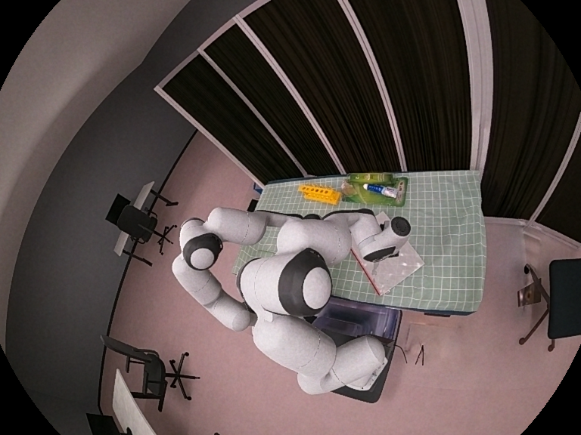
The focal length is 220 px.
Question: Of the point at (304, 291) and the yellow test tube rack at (328, 195), which lies nearer to the camera? Answer in JSON.
Answer: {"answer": "point at (304, 291)"}

Question: Between the point at (352, 379) and the point at (303, 106), which is nearer the lens? Answer in JSON.
Answer: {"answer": "point at (352, 379)"}

Question: How far off is the office chair at (526, 270) from the yellow test tube rack at (328, 195) in cm? Answer in JSON.
Answer: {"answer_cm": 155.0}

Question: So how far away from us is the green blister package at (358, 195) in this picture in cm? Answer in JSON.
Answer: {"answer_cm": 109.2}

Question: I'd like the distance from the camera to the office chair at (526, 270). I need it in cm. Answer in JSON.
Answer: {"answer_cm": 84.5}

Question: Which is nearest the camera out of the point at (321, 232) and the point at (213, 226)? Answer in JSON.
Answer: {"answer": "point at (321, 232)"}

